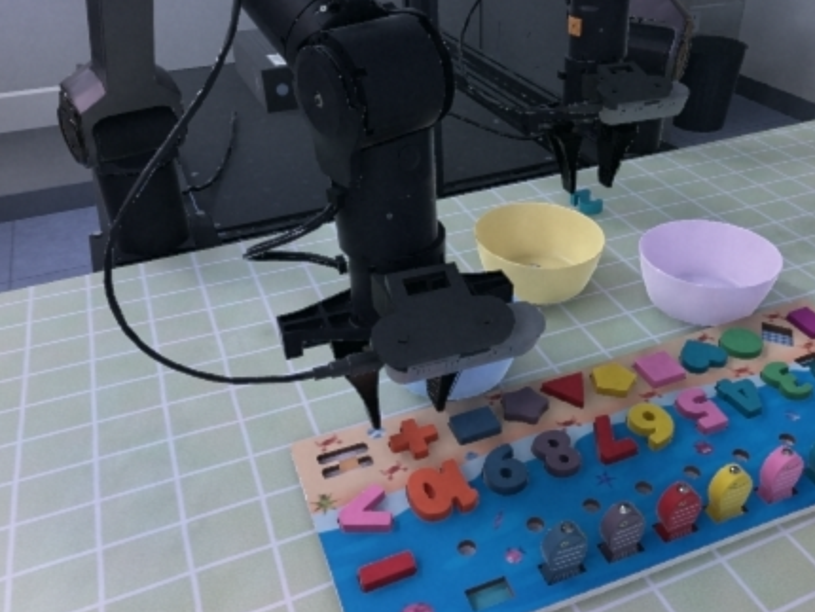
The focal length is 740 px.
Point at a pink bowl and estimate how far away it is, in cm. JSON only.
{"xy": [681, 275], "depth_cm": 69.3}
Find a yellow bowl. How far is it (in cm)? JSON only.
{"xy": [558, 245], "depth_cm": 71.9}
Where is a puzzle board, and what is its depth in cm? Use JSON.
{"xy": [503, 578], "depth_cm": 42.0}
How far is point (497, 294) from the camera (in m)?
0.47
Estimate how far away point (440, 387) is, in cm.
48.5
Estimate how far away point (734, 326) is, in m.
0.61
